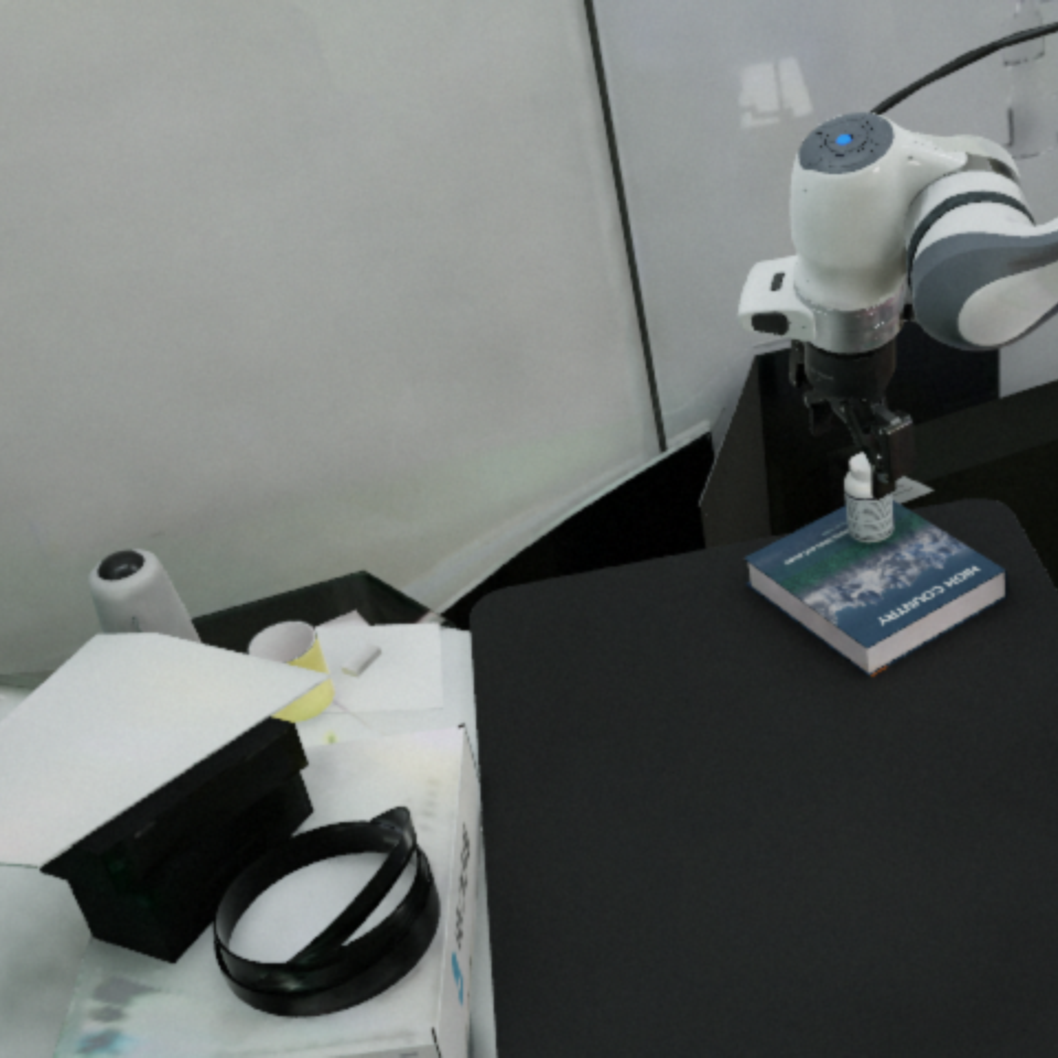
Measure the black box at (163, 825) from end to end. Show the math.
Real size ≈ 23.6 cm
Edge pixels: (77, 883), (299, 735)
Size in the image = √((299 − 77)² + (883 − 735)²) = 267 px
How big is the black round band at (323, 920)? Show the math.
Real size ≈ 20.3 cm
Edge pixels: (216, 957), (436, 883)
Size in the image = √((436 − 216)² + (957 − 883)²) = 232 px
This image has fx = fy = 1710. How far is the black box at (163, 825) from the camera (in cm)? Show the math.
Depth = focal length × real size ÷ size in the image = 1710 × 23.6 ÷ 267 = 151.1 cm
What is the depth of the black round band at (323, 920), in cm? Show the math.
Depth = focal length × real size ÷ size in the image = 1710 × 20.3 ÷ 232 = 149.6 cm
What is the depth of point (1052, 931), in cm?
160.0
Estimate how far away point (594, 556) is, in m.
2.77
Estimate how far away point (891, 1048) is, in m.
1.51
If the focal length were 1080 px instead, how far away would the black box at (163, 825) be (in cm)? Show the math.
Depth = focal length × real size ÷ size in the image = 1080 × 23.6 ÷ 267 = 95.5 cm
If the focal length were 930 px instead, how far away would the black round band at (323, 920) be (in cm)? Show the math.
Depth = focal length × real size ÷ size in the image = 930 × 20.3 ÷ 232 = 81.4 cm
